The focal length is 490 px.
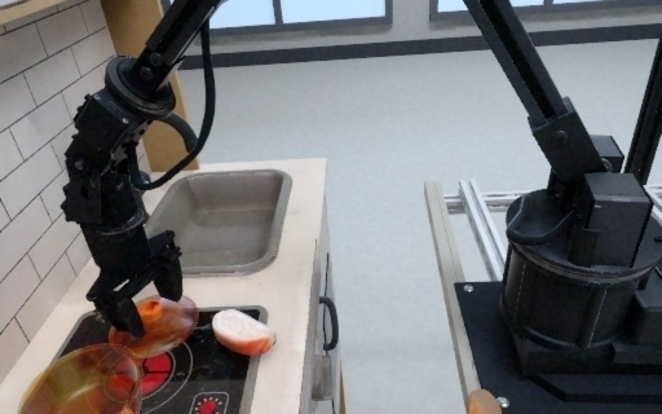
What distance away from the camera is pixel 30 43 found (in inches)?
19.87

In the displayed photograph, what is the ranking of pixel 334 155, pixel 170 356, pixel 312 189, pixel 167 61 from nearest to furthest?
pixel 167 61, pixel 170 356, pixel 312 189, pixel 334 155

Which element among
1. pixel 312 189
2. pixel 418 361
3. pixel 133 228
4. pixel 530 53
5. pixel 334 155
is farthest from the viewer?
pixel 334 155

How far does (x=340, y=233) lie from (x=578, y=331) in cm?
138.1

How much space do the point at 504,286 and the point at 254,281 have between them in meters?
0.264

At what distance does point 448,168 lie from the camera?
6.709 feet

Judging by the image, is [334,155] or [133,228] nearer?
[133,228]

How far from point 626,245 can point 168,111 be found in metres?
0.308

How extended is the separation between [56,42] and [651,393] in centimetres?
64.5

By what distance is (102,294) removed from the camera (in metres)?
0.410

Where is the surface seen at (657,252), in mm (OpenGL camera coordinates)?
(204, -29, -309)

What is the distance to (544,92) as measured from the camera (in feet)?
0.937

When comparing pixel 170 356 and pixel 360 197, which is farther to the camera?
pixel 360 197

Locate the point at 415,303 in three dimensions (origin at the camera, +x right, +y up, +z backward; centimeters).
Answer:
(23.9, -27.2, -139.5)

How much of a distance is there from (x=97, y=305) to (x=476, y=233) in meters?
0.389

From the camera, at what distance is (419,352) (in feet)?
4.087

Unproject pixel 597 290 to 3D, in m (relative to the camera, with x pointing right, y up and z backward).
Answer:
(0.168, -0.052, -0.311)

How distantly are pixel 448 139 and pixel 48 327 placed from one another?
6.615 feet

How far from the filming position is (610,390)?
0.345m

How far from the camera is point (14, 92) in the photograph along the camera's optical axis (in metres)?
0.479

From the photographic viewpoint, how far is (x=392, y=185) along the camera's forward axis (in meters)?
1.963

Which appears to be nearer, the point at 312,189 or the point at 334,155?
the point at 312,189

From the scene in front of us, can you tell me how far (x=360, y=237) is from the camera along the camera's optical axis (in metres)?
1.683
